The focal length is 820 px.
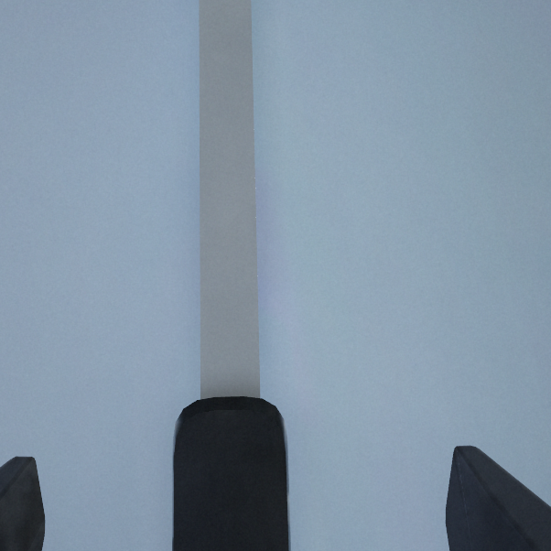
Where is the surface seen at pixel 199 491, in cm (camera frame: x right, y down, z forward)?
(-1.5, 4.4, 16.6)

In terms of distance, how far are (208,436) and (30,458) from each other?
58mm

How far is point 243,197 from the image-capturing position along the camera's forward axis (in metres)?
0.189

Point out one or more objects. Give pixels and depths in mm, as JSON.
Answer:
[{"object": "knife", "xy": [232, 426], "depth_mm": 169}]

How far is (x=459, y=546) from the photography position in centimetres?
11.2

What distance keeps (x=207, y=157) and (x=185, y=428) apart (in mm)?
63

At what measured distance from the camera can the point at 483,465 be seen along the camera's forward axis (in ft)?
0.348

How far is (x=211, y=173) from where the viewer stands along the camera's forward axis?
0.625ft

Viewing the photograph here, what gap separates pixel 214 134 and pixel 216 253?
29 millimetres

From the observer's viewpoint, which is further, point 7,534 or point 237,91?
point 237,91

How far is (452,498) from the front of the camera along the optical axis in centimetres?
11.6

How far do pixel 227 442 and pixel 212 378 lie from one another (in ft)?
0.053

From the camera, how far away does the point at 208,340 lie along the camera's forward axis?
0.181 meters

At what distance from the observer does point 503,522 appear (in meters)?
0.092

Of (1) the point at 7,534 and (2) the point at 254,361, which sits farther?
(2) the point at 254,361

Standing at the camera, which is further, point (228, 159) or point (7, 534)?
point (228, 159)

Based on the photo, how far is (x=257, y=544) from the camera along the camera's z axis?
0.538 feet

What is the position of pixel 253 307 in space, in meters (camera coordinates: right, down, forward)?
(-0.005, 0.007, 0.183)
